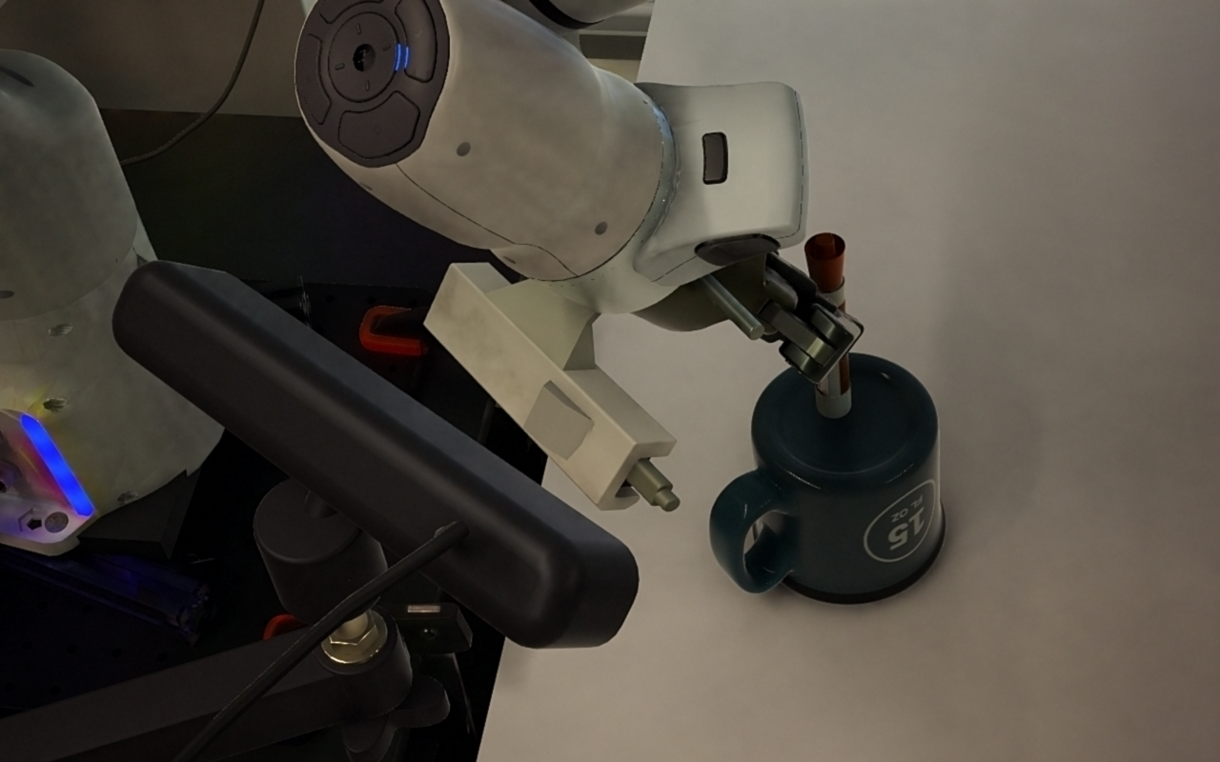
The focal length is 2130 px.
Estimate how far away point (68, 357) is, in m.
1.056
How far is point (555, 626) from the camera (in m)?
0.506
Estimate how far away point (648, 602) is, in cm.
113.1
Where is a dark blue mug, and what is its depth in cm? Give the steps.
Pixel: (823, 533)
Edge pixels: (735, 478), (939, 478)
Span in the image = 939 - 735 = 204 px
True span ≈ 10.5 cm
Depth = focal length × true span / span in the image = 2130 × 10.5 / 204 = 109.6 cm
